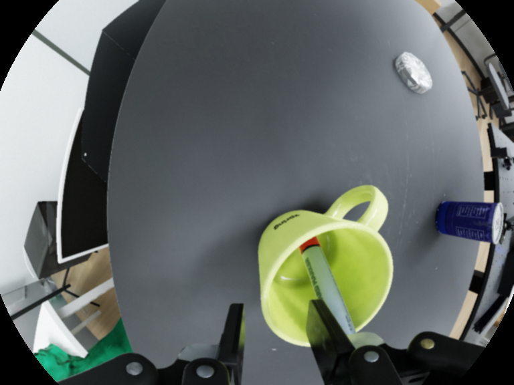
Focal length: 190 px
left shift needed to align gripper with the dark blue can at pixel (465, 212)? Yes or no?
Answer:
no
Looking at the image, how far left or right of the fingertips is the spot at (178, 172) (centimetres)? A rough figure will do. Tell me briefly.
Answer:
Estimate: 9 centimeters to the left.
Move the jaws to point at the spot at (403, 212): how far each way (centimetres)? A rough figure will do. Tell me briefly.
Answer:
That's 18 centimeters to the right and 4 centimeters up.
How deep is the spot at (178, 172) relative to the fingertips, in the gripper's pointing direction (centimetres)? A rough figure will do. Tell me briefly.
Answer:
Around 11 centimeters forward.
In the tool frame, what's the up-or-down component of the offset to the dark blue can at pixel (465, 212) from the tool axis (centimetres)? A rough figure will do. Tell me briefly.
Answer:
Target offset 4 centimeters up.
